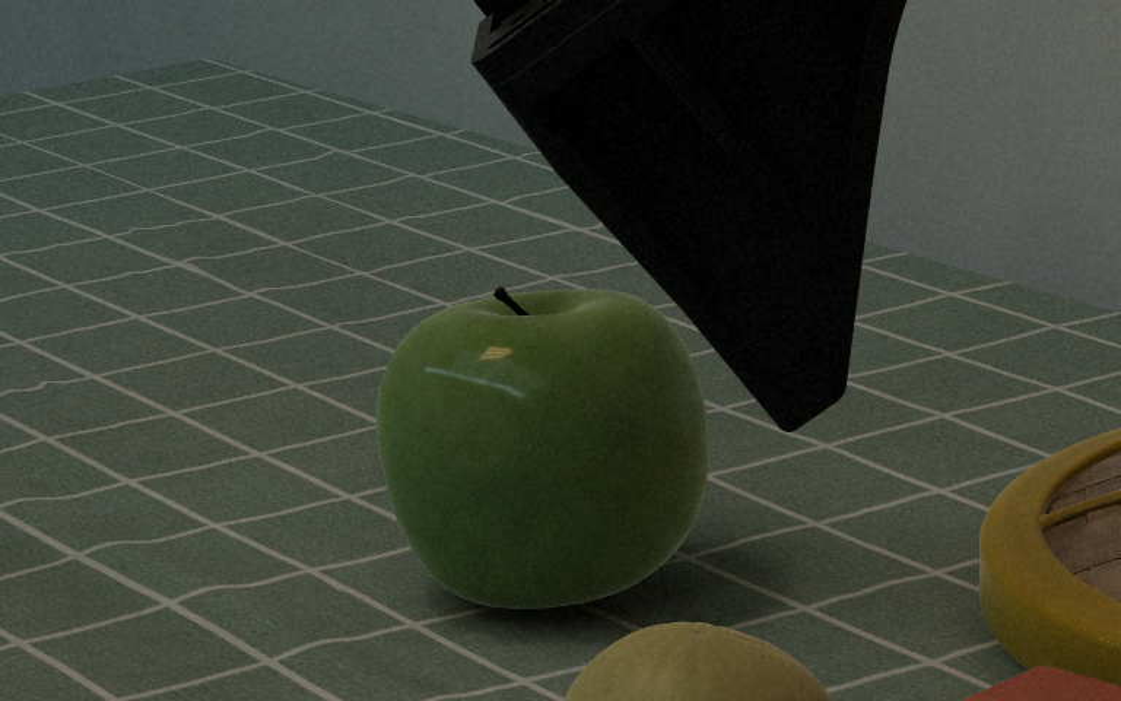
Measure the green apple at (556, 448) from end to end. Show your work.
Real span ~ 7.7 cm
Edge pixels: (378, 448), (709, 448)
Span in pixels = 709 - 378 = 331 px
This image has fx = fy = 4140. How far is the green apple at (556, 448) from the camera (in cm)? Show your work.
Distance from the camera = focal length * real span / span in pixels = 4140 * 7.7 / 331 = 96.3 cm
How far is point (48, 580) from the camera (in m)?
1.004
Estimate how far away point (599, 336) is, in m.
0.943
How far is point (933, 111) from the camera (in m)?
1.245
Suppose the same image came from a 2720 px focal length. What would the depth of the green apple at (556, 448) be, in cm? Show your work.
Distance from the camera = focal length * real span / span in pixels = 2720 * 7.7 / 331 = 63.3 cm
